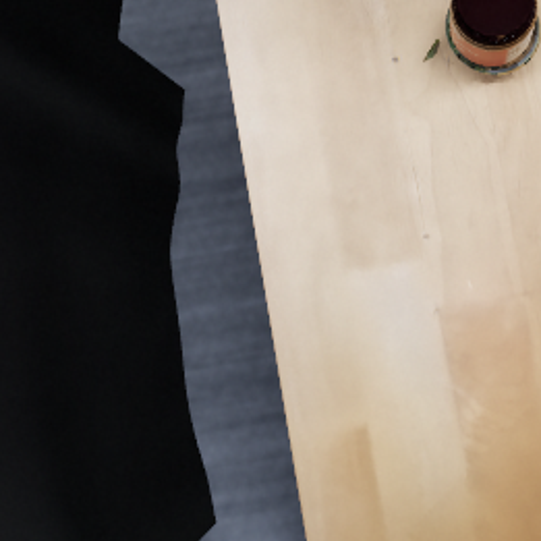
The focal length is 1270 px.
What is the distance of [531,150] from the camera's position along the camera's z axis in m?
1.09

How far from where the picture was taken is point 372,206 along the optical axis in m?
1.11

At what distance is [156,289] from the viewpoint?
188.5 centimetres

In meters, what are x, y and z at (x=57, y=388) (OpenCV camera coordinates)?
(-0.225, 0.124, 1.395)

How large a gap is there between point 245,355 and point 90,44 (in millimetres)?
654

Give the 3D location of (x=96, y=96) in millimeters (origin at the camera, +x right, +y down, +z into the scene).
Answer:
(-212, -214, 1567)

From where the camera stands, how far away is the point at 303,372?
1.12 meters

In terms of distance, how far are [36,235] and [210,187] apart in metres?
0.67

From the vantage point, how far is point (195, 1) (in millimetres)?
2020

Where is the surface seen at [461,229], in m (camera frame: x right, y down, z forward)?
(0.167, -0.036, 1.103)

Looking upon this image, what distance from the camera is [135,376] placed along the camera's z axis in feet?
5.60

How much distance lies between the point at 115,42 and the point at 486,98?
650 mm

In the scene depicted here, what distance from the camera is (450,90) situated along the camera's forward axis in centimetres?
110.6

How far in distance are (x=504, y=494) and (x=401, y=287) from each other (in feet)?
0.65

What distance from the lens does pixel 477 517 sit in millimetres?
1096

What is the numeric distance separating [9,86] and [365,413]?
47.7 centimetres

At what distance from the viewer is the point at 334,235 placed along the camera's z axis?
3.669 ft
